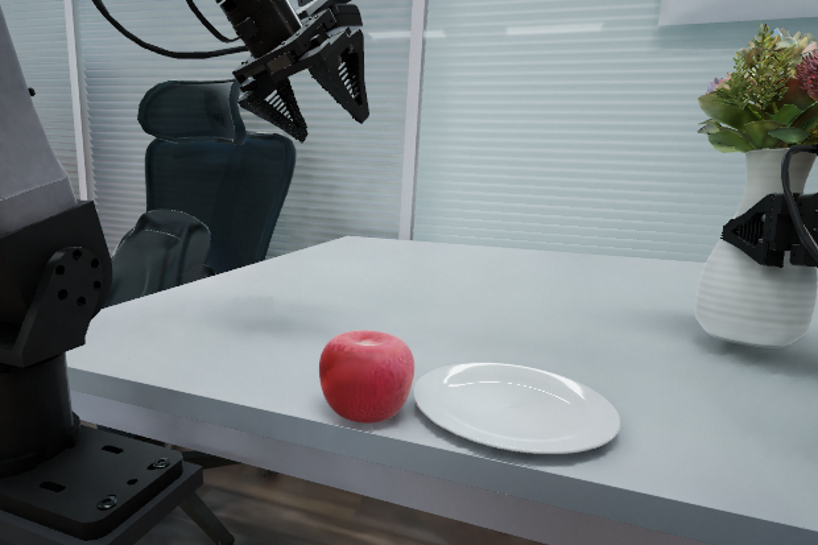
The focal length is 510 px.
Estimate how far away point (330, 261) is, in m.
1.04
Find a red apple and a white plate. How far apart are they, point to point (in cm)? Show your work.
Red apple: pixel (384, 374), depth ~ 36.4 cm
White plate: pixel (540, 420), depth ~ 39.0 cm
Difference across the image ~ 12.7 cm
Depth difference = 39.0 - 36.4 = 2.6 cm
Straight-line distance = sqrt(difference across the image**2 + depth difference**2) = sqrt(12.7**2 + 2.6**2) = 13.0 cm
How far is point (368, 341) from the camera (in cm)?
40.0
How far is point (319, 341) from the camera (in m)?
0.57
